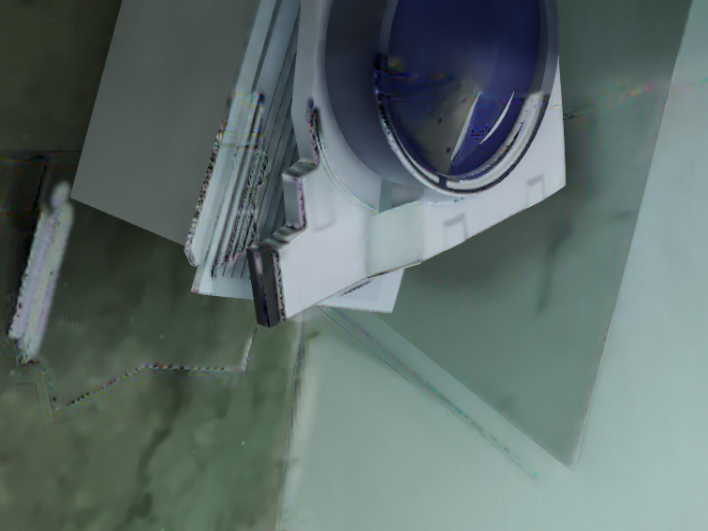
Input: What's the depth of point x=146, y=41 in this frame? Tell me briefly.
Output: Maybe 1171 millimetres.
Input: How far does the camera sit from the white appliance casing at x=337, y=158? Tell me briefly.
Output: It's about 980 millimetres away.
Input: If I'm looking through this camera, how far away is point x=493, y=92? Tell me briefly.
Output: Roughly 1020 millimetres.
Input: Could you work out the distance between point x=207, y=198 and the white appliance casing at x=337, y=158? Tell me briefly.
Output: 124 millimetres or so.
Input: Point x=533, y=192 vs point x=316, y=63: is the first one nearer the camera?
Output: no
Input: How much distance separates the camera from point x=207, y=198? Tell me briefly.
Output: Somewhere near 970 millimetres.
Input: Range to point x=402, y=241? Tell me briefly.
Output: Roughly 1015 millimetres from the viewpoint.
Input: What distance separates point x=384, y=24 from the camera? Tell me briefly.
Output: Its depth is about 881 millimetres.
